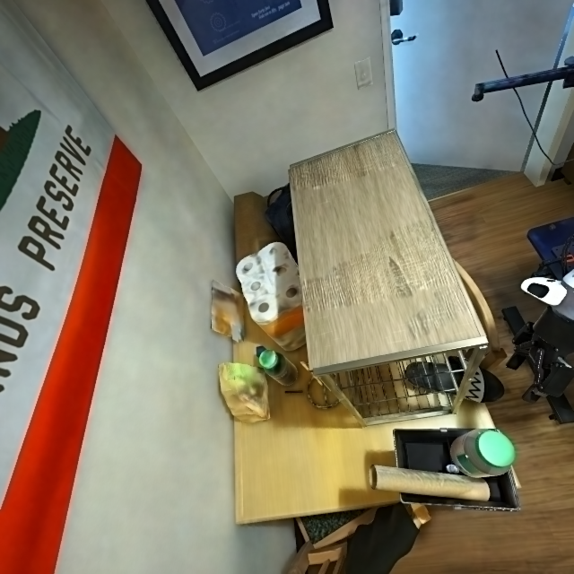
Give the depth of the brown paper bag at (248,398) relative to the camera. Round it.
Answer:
1.13 m.
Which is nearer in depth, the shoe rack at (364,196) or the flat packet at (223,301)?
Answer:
The shoe rack.
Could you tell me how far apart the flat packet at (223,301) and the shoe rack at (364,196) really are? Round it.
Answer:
0.85 m.
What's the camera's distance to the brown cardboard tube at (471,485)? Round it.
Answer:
0.68 m.
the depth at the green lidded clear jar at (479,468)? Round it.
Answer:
0.62 m.
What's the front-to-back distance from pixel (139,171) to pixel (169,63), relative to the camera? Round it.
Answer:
0.27 m.
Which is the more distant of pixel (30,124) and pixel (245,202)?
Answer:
Pixel (245,202).
